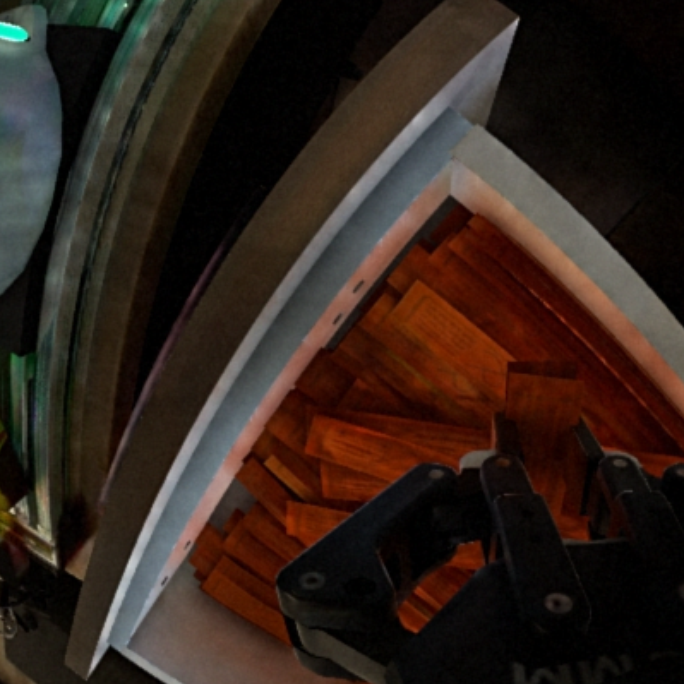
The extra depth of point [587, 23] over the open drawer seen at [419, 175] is 23 in.
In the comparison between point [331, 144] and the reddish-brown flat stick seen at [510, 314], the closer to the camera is point [331, 144].
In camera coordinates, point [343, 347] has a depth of 9 in.
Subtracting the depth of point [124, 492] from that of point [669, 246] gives 12 in.
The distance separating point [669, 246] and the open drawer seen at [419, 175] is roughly 20 in.
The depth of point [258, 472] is 10 in.
